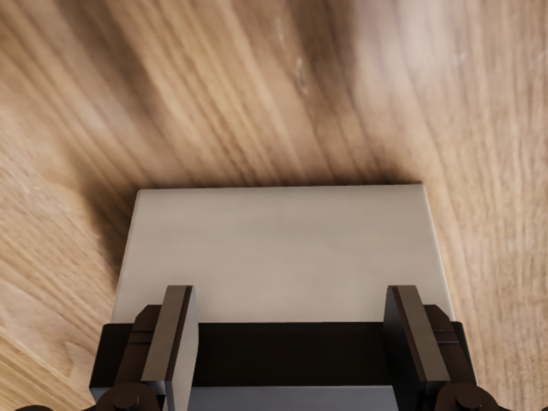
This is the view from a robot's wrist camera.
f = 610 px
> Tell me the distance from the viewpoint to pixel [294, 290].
about 19.8 centimetres
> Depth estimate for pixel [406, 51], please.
about 18.9 centimetres
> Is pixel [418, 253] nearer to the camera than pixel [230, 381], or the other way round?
pixel [230, 381]
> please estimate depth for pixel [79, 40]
about 18.5 centimetres
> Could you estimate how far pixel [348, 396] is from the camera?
about 17.9 centimetres
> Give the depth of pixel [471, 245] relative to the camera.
about 25.8 centimetres
